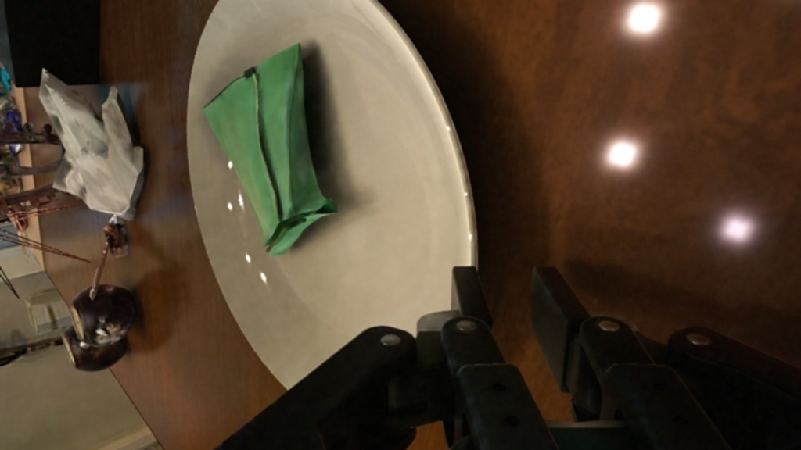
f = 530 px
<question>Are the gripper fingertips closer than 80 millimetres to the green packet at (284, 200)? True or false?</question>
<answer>false</answer>
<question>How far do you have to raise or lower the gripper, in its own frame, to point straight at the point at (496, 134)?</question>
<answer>up 46 millimetres</answer>
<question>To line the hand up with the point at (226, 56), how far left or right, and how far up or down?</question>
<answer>left 128 millimetres, up 72 millimetres</answer>
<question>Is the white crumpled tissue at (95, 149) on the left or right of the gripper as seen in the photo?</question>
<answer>left</answer>
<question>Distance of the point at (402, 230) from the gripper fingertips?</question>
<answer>75 millimetres</answer>
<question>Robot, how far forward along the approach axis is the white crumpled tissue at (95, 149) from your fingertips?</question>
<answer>297 millimetres</answer>
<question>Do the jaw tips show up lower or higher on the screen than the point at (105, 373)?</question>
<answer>higher</answer>
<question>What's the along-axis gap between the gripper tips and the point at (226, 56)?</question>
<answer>142 millimetres</answer>
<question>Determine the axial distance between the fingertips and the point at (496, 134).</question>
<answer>42 millimetres</answer>
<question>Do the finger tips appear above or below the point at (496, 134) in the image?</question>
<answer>below</answer>
